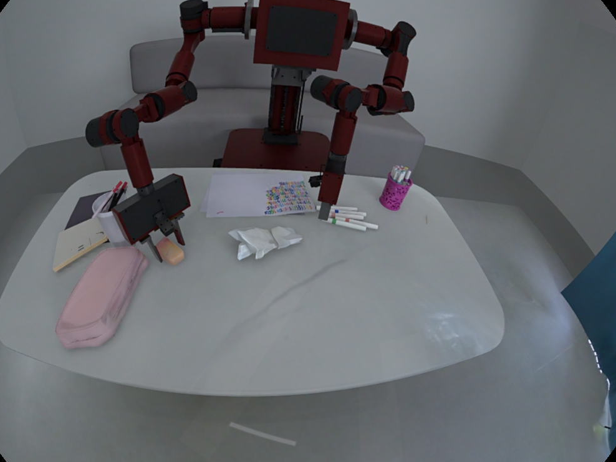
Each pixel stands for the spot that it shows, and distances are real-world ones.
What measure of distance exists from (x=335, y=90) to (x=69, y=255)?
28.85 inches

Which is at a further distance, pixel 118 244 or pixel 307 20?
pixel 307 20

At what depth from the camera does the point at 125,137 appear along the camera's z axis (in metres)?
0.352

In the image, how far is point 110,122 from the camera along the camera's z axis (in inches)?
13.08

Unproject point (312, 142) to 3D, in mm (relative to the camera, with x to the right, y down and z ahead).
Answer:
(22, -461, 1298)

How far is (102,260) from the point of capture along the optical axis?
43.5 cm

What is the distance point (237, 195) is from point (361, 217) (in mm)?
365

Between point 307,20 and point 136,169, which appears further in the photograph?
point 307,20

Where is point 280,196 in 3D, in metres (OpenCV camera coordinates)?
(-0.080, -0.103, 0.761)

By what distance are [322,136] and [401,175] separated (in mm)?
763

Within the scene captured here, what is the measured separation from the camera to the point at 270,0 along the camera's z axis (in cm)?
60.3

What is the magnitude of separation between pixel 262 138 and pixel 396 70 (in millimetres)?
752

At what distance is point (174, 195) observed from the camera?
1.583 feet

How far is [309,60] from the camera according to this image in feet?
2.551

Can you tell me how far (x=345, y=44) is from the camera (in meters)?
0.782

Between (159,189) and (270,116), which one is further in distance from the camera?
(270,116)

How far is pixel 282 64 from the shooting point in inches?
30.54
